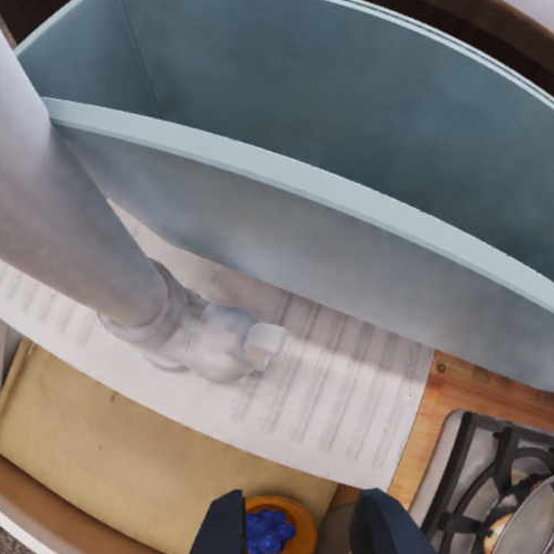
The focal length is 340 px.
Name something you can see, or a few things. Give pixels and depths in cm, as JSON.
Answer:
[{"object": "silver metal pan", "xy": [548, 504], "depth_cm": 14.4}]

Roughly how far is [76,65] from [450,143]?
0.320 feet

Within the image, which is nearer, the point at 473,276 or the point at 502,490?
the point at 473,276

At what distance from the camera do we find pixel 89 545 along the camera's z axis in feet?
0.60

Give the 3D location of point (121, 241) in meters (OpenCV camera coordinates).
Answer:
(-0.037, -0.009, 0.076)

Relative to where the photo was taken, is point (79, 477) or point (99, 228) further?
point (79, 477)

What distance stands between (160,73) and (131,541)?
1.111ft

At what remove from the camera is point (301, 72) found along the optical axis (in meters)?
0.08

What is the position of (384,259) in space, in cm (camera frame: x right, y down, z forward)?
(1.9, -0.3, 5.8)

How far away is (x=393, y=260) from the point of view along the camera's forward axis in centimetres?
5.7

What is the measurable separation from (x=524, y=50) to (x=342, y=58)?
16.0cm

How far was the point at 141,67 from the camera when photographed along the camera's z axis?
0.09 metres

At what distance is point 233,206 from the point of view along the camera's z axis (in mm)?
62

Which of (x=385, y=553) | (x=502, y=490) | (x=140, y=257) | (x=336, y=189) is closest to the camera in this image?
(x=336, y=189)

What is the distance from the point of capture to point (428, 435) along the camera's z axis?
0.19 m

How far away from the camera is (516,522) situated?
141 millimetres

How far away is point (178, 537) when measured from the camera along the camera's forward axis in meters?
0.23

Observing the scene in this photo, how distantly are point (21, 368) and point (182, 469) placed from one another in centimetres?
18.7
